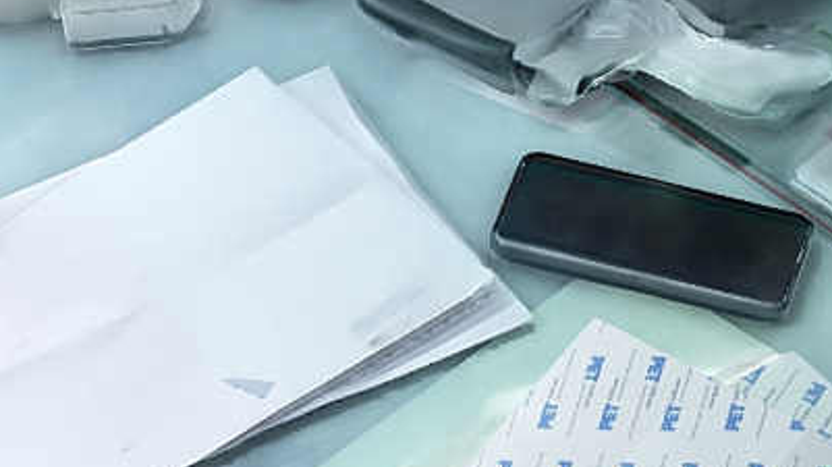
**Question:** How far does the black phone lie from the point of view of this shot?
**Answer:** around 1088 millimeters

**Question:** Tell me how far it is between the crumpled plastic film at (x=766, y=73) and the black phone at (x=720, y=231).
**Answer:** around 128 millimeters

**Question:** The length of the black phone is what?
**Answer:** around 160 millimeters

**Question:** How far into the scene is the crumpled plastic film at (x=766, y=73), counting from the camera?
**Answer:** around 1164 millimeters

